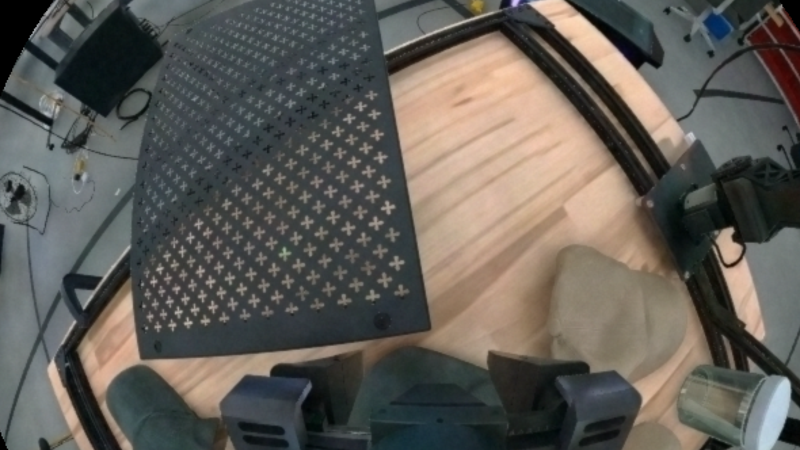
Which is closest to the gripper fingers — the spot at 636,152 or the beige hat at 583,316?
The closer one is the beige hat at 583,316.
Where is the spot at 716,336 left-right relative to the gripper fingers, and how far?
Around 421 mm to the right.
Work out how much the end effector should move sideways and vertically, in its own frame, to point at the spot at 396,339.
Aligning the claw with the spot at 396,339 in the gripper's own frame takes 27 mm to the left and 31 mm down.
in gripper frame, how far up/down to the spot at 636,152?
The gripper's vertical error to the spot at 636,152, expressed in its own frame, is 187 mm up.
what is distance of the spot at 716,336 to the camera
284 mm or so.
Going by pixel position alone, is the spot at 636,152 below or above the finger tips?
The spot at 636,152 appears above the finger tips in the frame.
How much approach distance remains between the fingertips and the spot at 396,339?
Roughly 95 mm.
